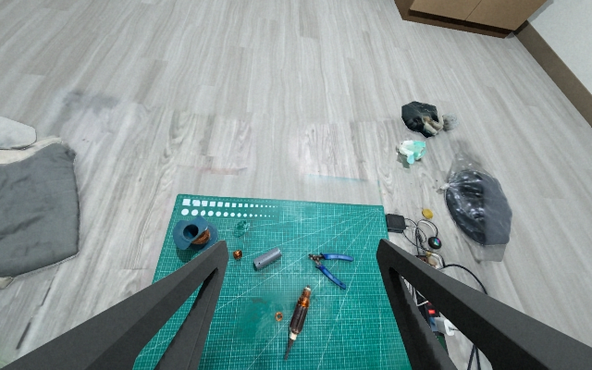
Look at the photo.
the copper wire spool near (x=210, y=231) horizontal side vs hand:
Left
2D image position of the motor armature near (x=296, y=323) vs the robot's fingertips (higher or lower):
Lower
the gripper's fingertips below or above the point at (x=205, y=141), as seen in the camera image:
Below
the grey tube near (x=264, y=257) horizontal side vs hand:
Left
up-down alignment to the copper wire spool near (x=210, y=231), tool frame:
Down: 24 cm
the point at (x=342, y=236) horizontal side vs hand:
Right
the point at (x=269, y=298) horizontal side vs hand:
Left
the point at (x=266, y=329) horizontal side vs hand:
Left
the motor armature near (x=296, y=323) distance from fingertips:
39 cm
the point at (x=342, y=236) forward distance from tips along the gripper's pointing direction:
32 cm
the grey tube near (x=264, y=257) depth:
44 cm
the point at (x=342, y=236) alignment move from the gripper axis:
Right: 13 cm, down: 28 cm
